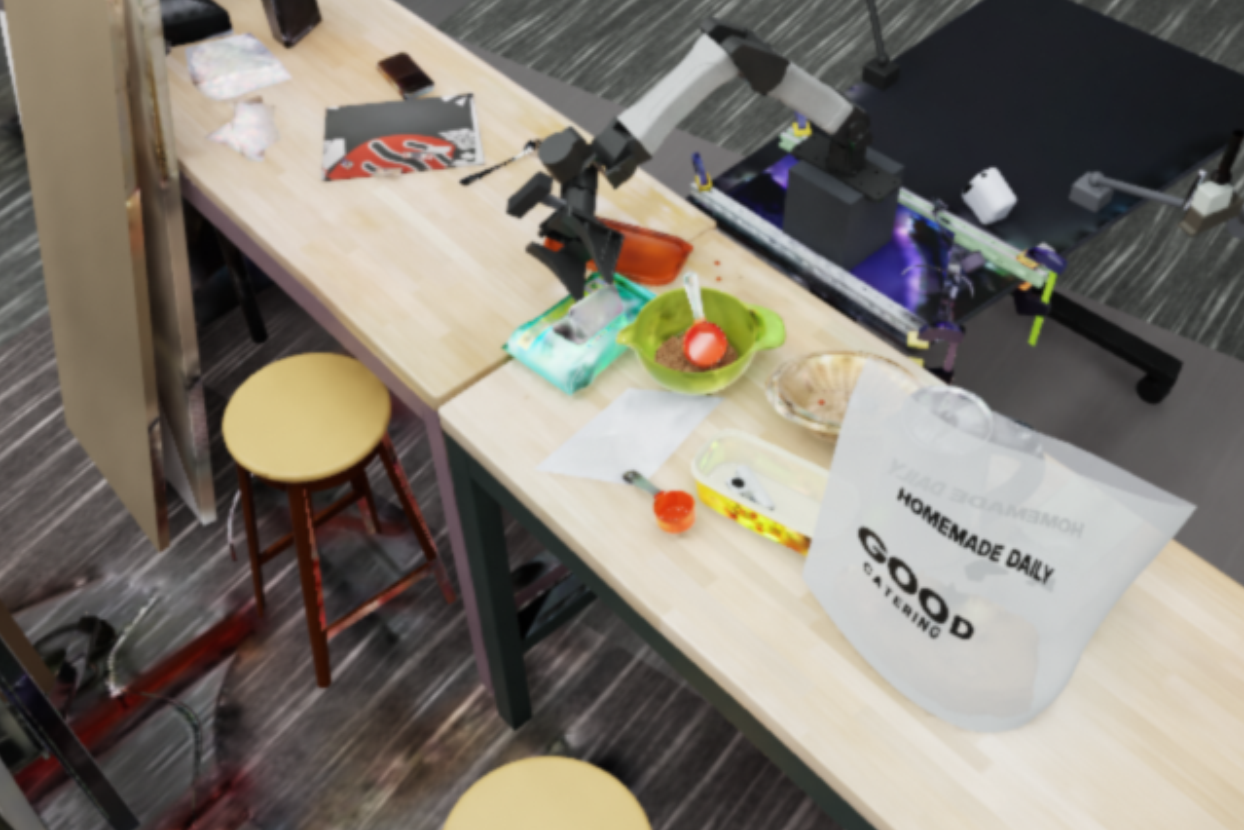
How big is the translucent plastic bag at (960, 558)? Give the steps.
Real size ≈ 34.6 cm
Endpoints: (825, 491), (1097, 627)
Size in pixels = sqrt((1097 - 825)^2 + (627 - 491)^2) = 304 px
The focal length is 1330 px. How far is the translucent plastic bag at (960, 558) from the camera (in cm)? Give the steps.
Distance from the camera = focal length * real size / size in pixels = 1330 * 34.6 / 304 = 151.4 cm
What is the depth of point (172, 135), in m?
2.439
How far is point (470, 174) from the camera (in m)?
2.400
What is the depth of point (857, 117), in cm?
220.3
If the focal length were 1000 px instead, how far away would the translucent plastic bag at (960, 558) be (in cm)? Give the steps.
Distance from the camera = focal length * real size / size in pixels = 1000 * 34.6 / 304 = 113.8 cm
